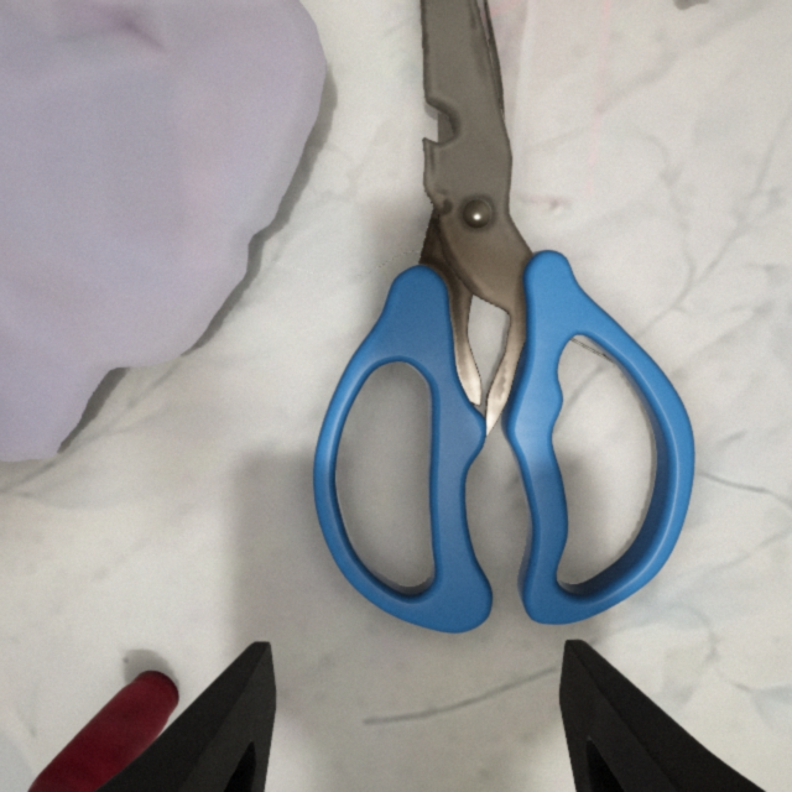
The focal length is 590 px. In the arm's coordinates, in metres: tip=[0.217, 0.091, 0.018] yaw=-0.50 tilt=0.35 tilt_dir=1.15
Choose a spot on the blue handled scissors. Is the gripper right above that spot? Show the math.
Blue handled scissors: at (462, 217)
Going straight down, the gripper lands at: (417, 548)
Offset right in the picture ≈ 0.013 m
Offset up in the picture ≈ 0.095 m
Picture right, in the arm's axes = (cos(yaw), sin(yaw)) = (cos(-0.50), sin(-0.50)) = (0.878, -0.479)
Picture up, in the arm's axes = (-sin(yaw), cos(yaw)) = (0.479, 0.878)
Move = offset right × picture right + offset up × picture up = 0.013 × (0.878, -0.479) + 0.095 × (0.479, 0.878) = (0.057, 0.077) m
Goal = tip + move = (0.217, 0.091) + (0.057, 0.077) = (0.274, 0.168) m
Length of the move = √(0.057² + 0.077²) = 0.096 m
Lined up (within 0.02 m)? 0.096 ≥ 0.02, so no
